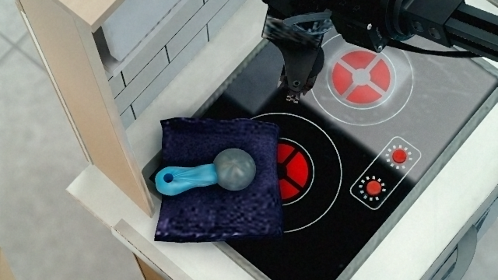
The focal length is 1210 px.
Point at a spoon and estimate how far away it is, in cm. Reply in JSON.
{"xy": [233, 176], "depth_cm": 100.7}
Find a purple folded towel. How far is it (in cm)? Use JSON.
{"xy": [258, 201], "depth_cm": 101.0}
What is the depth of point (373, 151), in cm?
104.0
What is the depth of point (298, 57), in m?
0.925
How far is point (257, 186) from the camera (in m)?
1.015
